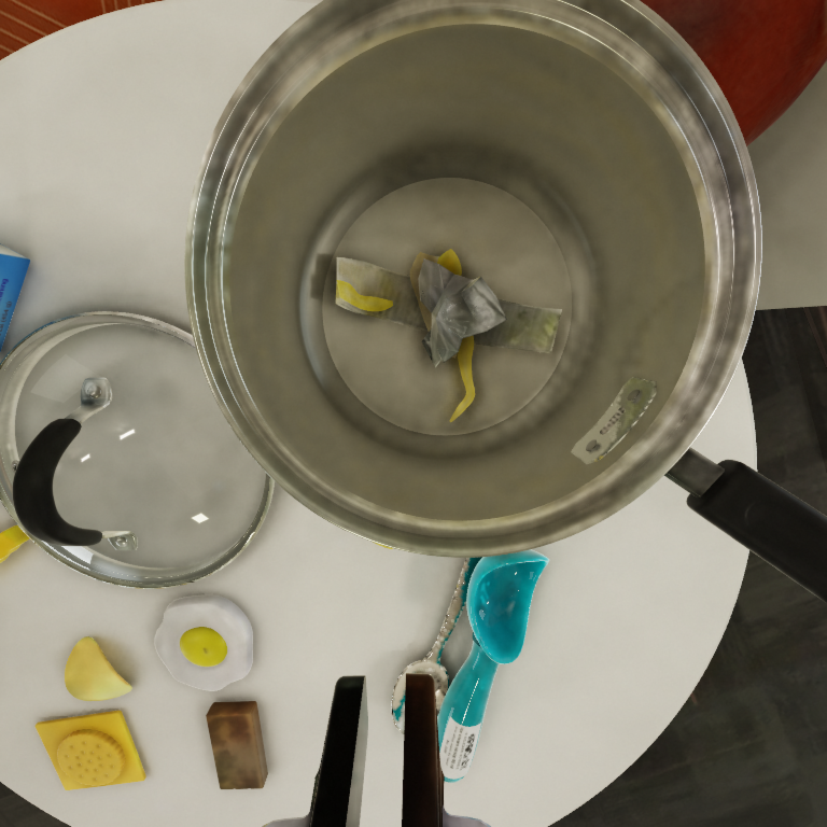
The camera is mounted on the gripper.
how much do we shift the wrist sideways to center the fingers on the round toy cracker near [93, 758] left by 8.8in
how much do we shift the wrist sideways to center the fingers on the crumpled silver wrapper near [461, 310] right by 1.2in
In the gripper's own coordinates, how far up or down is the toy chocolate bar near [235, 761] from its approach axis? down by 8.6in
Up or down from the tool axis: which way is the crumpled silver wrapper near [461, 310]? up
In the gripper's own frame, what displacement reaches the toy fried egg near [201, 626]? left by 5.2in, down by 4.3in and forward by 4.9in
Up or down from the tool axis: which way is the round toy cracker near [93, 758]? down
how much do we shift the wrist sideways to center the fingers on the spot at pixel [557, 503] right by 2.4in
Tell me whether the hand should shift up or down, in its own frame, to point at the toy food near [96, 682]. down
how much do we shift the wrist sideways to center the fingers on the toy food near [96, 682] left by 8.2in
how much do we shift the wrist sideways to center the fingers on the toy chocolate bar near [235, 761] left by 4.7in
